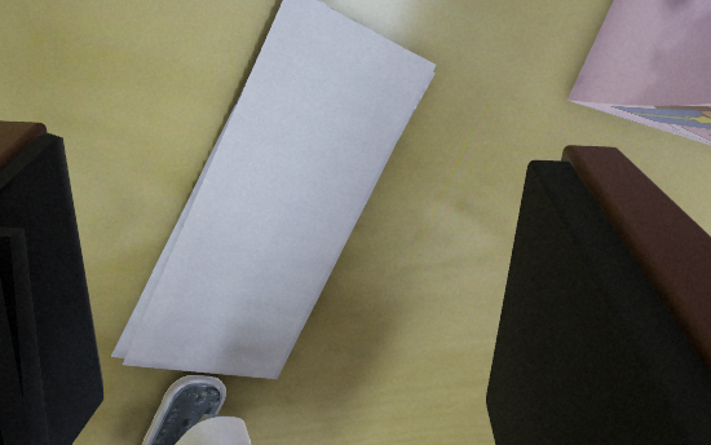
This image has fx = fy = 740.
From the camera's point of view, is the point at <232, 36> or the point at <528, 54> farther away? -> The point at <528, 54>
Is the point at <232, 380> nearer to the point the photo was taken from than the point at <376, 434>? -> Yes
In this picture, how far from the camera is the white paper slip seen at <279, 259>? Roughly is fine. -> Approximately 27 cm
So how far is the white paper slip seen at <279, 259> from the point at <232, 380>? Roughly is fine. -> Approximately 6 cm
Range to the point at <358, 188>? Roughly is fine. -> Approximately 28 cm
